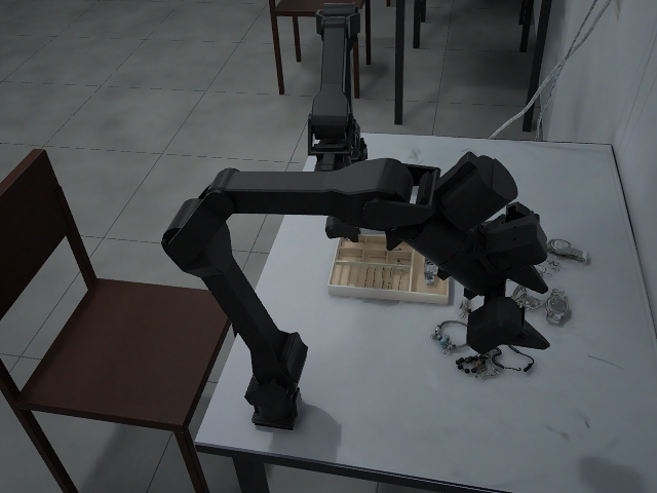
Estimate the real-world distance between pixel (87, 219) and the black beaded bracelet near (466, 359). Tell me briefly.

About 79.4 inches, straight-line.

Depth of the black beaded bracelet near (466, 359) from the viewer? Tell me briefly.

Roughly 43.0 inches from the viewpoint.

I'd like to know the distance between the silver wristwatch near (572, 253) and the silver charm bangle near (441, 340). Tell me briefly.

Roughly 13.5 inches in a straight line.

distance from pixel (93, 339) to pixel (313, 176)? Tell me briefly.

41.6 inches or so.

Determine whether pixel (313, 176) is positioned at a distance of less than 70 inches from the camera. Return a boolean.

true

